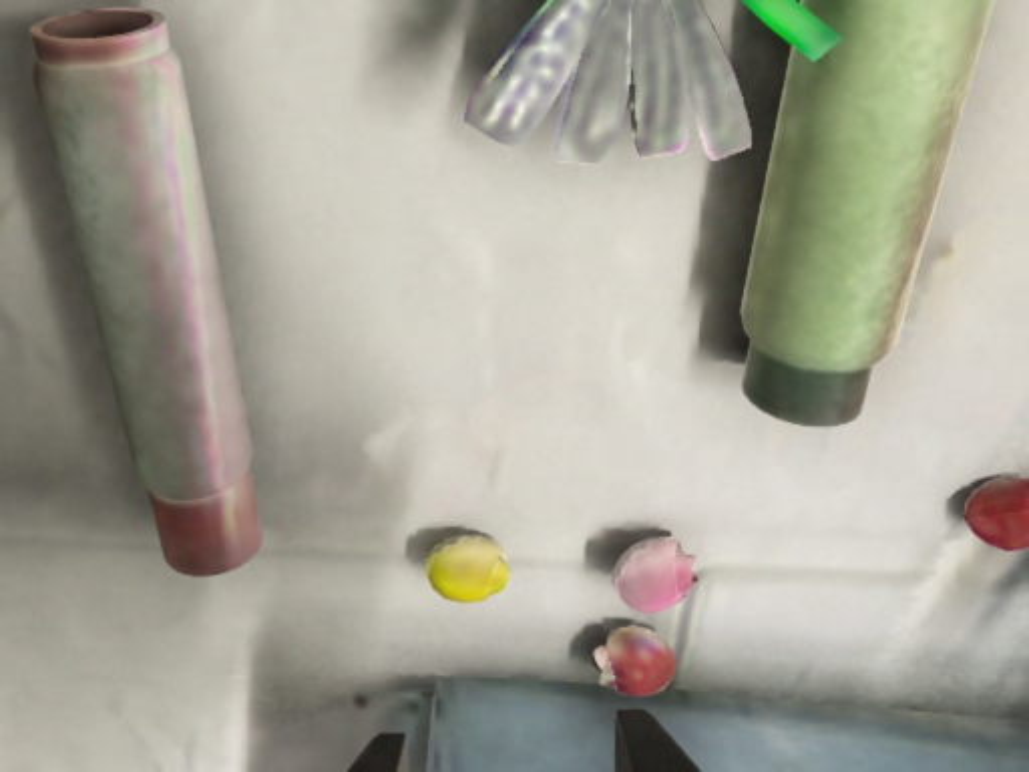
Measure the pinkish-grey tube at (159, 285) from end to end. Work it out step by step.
Physical size ~ 6.1 cm
Endpoints: (91, 10), (231, 570)
Size in pixels = sqrt((231 - 91)**2 + (570 - 10)**2) = 577 px
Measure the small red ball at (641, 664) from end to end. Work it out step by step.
Physical size ~ 1.0 cm
Endpoints: (599, 645), (672, 678)
Size in pixels = sqrt((672 - 599)**2 + (678 - 645)**2) = 80 px
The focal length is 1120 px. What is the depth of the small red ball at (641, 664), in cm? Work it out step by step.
Distance from the camera = focal length * physical size / size in pixels = 1120 * 1.0 / 80 = 14.0 cm
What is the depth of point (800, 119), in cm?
10.4
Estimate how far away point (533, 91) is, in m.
0.10
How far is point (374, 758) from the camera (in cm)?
10.1
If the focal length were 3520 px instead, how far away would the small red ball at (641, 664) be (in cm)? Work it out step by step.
Distance from the camera = focal length * physical size / size in pixels = 3520 * 1.0 / 80 = 44.0 cm
